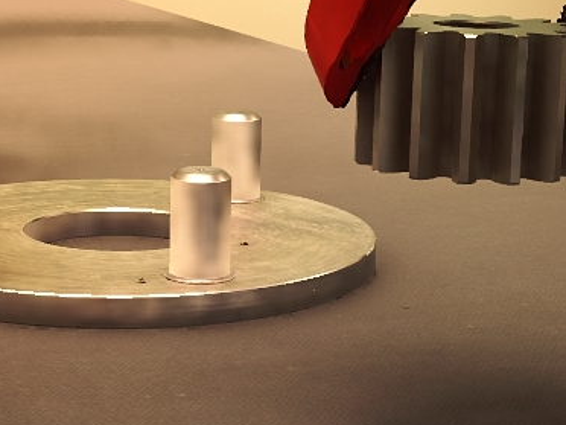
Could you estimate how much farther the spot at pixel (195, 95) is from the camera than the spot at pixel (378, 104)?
Around 45.8 centimetres deeper.
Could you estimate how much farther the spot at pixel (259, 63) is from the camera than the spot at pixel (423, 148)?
Around 58.4 centimetres deeper.
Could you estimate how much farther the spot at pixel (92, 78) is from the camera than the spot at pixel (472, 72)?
Around 51.4 centimetres deeper.
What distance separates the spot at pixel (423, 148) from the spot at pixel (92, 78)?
Estimated: 52.4 centimetres.
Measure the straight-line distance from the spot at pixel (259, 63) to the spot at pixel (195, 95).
Roughly 12.7 centimetres.
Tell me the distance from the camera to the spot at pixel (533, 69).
Close to 28.0 centimetres.
